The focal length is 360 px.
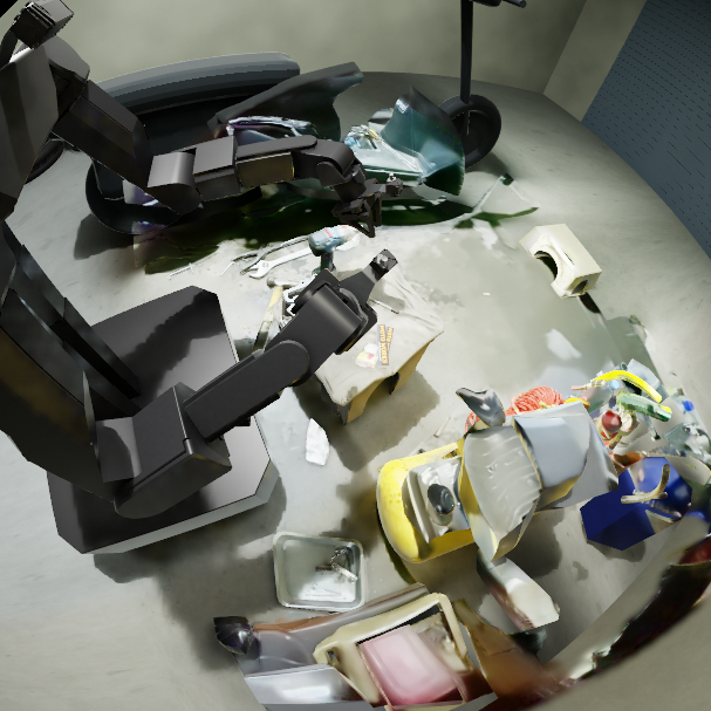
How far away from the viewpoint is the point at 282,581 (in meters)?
0.81

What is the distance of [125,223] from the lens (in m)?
1.20

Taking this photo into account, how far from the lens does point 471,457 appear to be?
0.46 m

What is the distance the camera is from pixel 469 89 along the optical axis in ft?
4.12

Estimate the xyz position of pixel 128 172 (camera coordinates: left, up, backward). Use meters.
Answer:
(0.391, 0.317, -0.472)

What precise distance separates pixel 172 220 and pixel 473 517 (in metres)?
1.51

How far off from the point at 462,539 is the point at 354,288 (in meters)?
0.58

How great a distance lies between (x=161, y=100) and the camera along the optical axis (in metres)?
0.80

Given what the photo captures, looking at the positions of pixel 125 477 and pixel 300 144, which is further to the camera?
pixel 300 144

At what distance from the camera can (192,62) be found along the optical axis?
2.737ft

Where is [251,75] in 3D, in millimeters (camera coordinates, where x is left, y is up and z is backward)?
(339, 888, -857)

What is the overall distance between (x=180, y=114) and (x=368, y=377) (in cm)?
105.1

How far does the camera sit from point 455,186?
1305 millimetres

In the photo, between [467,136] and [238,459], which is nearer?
[238,459]

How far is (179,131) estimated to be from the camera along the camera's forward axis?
94.4 cm

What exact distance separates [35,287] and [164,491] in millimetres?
377

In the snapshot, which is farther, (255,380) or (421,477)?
(421,477)
